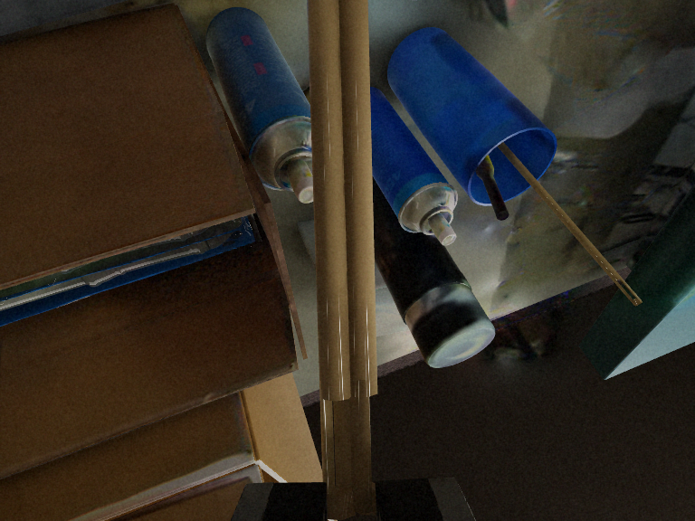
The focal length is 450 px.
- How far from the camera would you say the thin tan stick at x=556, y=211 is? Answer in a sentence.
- Its depth is about 0.354 meters.
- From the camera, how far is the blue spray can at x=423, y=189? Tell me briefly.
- Looks like 0.349 meters.
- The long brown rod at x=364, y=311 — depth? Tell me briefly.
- Maybe 0.081 meters.
